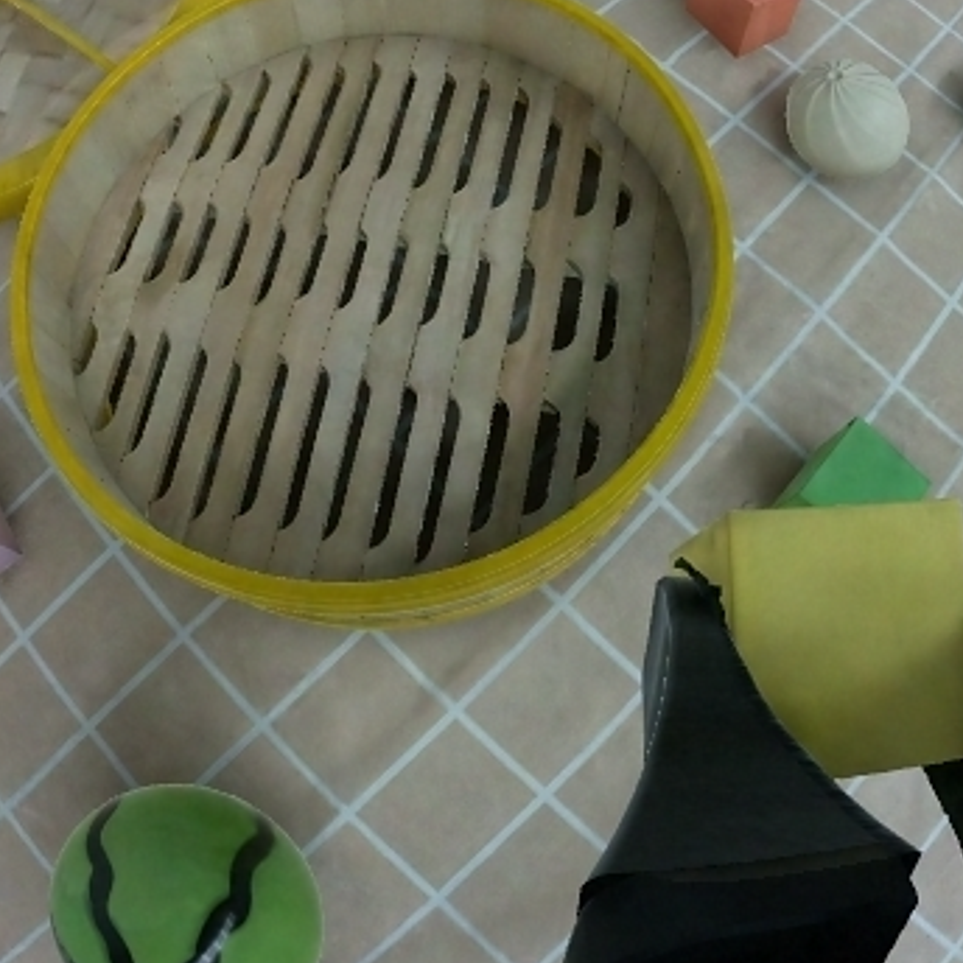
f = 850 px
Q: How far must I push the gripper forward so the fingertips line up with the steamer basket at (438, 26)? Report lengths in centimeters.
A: 23.1
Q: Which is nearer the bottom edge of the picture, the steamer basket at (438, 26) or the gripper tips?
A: the gripper tips
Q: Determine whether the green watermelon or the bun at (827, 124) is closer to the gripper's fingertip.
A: green watermelon
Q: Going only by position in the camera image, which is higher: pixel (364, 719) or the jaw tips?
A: the jaw tips
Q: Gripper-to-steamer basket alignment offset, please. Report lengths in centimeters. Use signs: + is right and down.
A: [-6.3, -9.9]
